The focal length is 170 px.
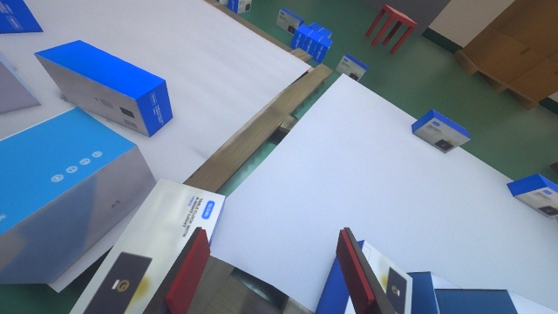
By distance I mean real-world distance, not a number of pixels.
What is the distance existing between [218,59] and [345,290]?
68.8cm

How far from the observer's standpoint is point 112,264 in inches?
7.36

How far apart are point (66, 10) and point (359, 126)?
94.6 cm

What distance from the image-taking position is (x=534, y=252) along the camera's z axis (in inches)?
21.87

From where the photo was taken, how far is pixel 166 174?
1.061 feet

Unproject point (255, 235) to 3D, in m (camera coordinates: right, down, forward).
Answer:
(-0.042, 0.144, 0.317)

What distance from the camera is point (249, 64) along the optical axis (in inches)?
24.99

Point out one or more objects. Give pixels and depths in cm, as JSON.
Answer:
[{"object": "product box", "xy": [452, 133], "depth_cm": 68.3}]

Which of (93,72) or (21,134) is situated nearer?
(21,134)

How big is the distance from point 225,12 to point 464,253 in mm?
1251

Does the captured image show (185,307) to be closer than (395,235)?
Yes

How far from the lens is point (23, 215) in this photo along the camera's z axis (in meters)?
0.147

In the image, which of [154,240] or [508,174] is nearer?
[154,240]

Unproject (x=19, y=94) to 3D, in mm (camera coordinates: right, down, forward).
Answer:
(-436, -105, 293)

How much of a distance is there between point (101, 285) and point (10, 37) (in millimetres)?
595

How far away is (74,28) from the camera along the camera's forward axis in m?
0.455

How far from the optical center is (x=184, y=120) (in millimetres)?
403

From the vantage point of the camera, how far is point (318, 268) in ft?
1.055
